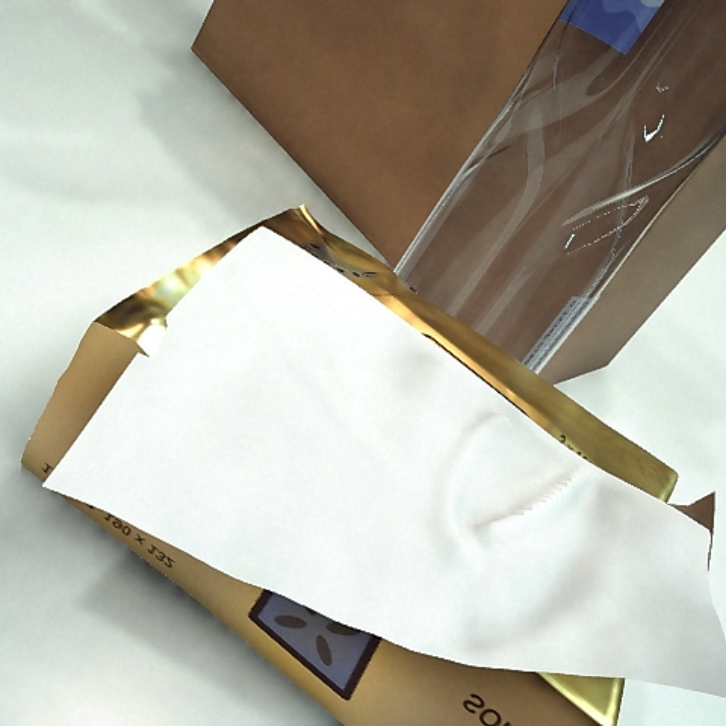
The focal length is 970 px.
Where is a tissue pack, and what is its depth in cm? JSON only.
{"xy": [336, 471], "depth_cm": 19.1}
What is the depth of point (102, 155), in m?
0.348
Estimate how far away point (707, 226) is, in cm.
38.4
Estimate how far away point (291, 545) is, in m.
0.182
